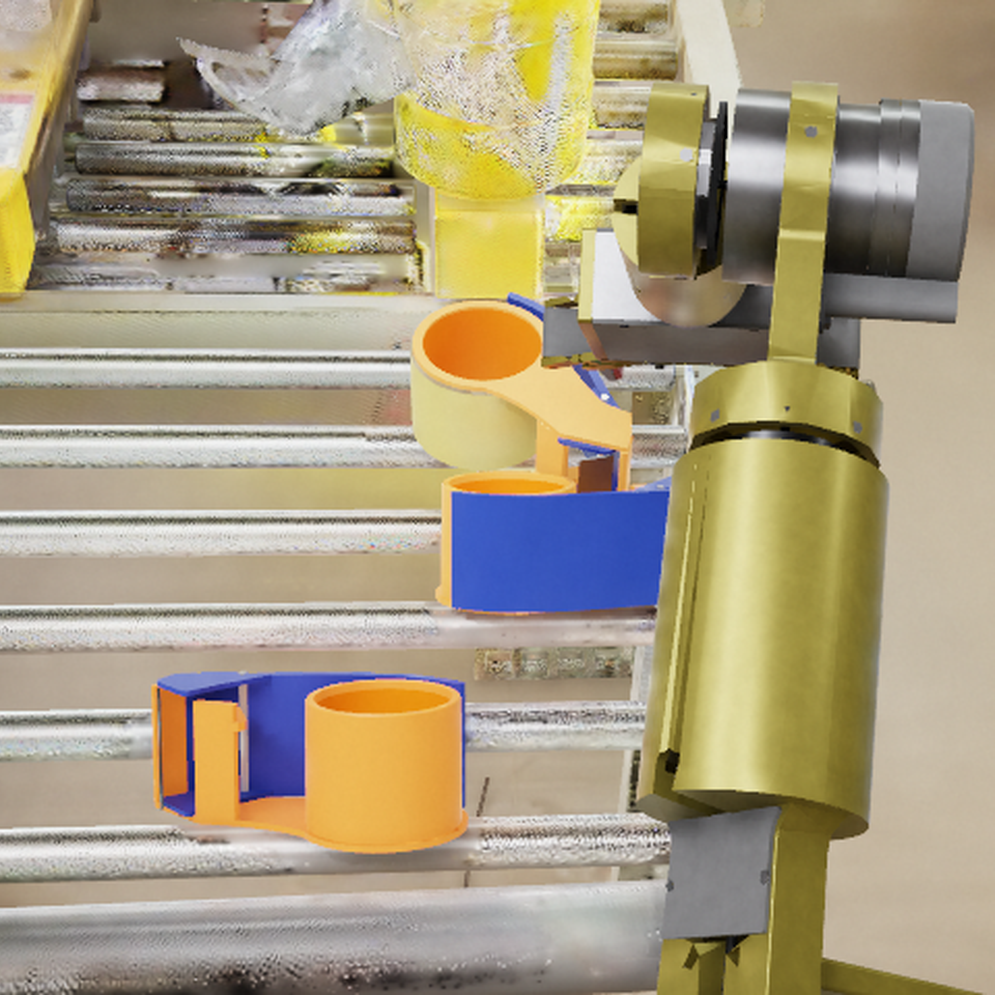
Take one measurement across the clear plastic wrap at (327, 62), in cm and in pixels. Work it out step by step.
Real size ≈ 11.0 cm
Opposite edges: (219, 93), (404, 42)
Size in the image = sqrt((404 - 219)^2 + (93 - 42)^2) = 192 px
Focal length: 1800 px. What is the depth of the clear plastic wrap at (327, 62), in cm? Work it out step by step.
Depth = focal length * real size / size in the image = 1800 * 11.0 / 192 = 103.1 cm
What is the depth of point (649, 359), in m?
0.812
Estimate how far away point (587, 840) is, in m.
0.851
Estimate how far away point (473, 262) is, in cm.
112.2
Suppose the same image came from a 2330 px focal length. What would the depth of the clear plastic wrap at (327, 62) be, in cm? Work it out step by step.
Depth = focal length * real size / size in the image = 2330 * 11.0 / 192 = 133.5 cm
